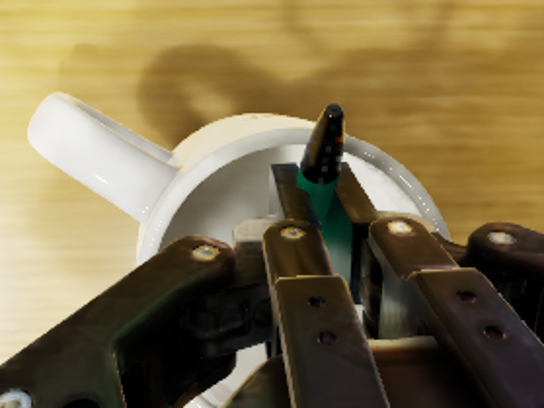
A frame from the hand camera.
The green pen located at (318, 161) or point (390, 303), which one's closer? point (390, 303)
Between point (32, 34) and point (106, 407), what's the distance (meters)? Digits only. 0.211
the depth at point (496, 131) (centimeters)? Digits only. 28.5
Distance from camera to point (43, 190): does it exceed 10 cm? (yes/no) Yes.
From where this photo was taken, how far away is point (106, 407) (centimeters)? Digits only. 8.4
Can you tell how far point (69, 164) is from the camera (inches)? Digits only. 6.9
